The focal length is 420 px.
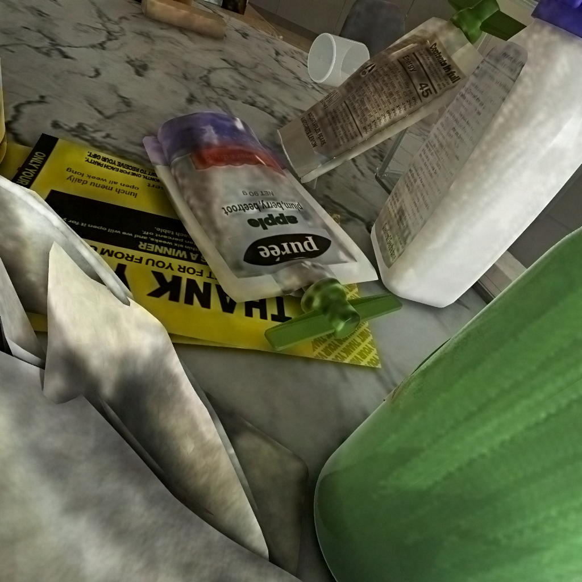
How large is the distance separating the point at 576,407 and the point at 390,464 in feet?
0.132

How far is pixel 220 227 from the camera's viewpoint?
16.6 cm

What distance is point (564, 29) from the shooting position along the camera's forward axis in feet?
0.465

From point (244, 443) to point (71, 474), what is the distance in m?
0.058

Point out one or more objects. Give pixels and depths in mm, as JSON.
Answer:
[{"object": "packet", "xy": [271, 253], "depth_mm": 169}, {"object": "brown block", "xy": [181, 17], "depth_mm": 395}, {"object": "bottle", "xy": [494, 161], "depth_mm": 156}, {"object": "food pouch", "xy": [422, 69], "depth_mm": 213}]

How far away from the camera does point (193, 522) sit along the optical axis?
72 mm

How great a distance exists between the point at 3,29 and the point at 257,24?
49.0cm

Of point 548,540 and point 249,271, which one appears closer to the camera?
point 548,540

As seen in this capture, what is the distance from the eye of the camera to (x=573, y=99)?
143mm

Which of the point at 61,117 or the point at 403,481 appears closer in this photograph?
the point at 403,481

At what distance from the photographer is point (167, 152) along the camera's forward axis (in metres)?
0.192

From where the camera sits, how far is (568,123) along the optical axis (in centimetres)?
14.5

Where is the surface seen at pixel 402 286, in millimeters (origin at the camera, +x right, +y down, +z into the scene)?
(53, -2, 200)

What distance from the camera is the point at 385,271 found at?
0.677 feet

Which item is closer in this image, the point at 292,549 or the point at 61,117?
the point at 292,549

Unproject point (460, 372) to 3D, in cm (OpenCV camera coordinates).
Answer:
(3.0, 1.5, 7.5)

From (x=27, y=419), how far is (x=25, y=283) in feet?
0.112

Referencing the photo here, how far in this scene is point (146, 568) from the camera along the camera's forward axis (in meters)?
0.064
